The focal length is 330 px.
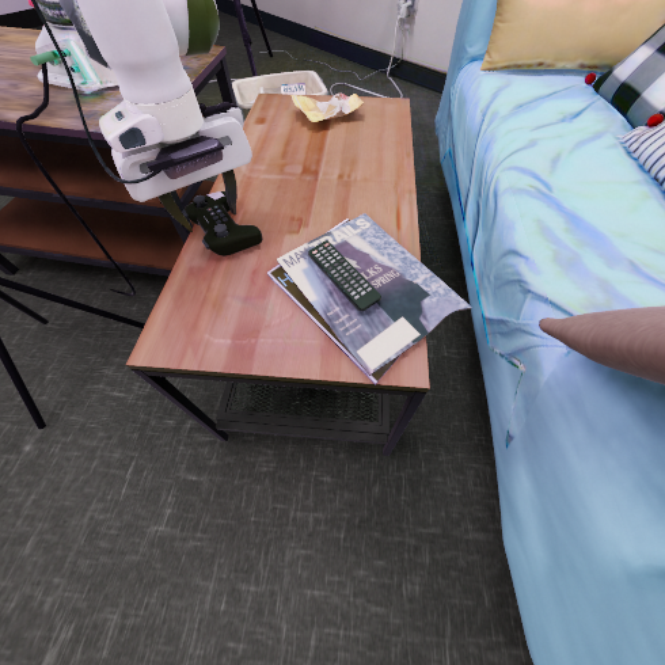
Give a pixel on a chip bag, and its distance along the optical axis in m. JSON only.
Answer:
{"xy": [333, 106], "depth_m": 0.841}

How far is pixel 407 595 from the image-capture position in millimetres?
718

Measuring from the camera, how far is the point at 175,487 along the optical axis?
84.1 centimetres

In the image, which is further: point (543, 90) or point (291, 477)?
point (543, 90)

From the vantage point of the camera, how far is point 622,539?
0.39 m

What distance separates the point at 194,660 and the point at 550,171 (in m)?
1.29

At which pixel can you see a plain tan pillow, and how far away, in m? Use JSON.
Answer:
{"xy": [591, 42], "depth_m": 0.935}

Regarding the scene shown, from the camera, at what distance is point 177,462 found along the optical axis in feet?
2.86

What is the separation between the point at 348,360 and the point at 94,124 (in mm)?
724

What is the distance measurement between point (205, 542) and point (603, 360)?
859 mm

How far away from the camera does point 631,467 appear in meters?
0.41

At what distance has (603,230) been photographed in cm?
63.2

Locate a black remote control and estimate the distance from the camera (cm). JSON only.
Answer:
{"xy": [319, 257], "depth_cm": 56.5}

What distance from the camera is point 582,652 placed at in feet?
1.34

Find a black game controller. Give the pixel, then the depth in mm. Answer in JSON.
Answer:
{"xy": [227, 239], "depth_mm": 579}

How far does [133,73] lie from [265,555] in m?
0.90

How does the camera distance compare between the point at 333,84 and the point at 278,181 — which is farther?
the point at 333,84

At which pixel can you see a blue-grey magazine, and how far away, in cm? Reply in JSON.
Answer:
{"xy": [395, 318], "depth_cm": 51.6}

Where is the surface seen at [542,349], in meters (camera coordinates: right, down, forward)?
(0.365, 0.028, 0.557)

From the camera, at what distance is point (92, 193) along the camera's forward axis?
0.83 meters

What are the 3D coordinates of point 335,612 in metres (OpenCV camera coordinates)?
(0.010, 0.586, 0.708)
